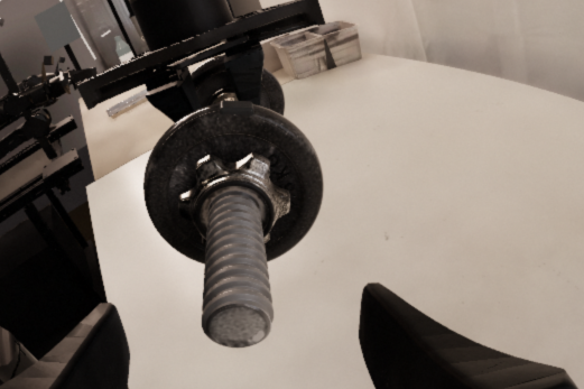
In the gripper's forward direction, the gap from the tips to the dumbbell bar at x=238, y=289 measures 11 mm.
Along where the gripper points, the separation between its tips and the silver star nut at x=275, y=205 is 81 mm.
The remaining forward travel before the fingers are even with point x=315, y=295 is 217 mm.
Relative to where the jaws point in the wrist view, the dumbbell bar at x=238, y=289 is 4 mm up.
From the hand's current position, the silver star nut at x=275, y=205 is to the right.
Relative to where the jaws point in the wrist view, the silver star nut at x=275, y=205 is 7 mm up.
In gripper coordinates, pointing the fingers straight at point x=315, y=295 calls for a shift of 79 mm right and 131 mm down.
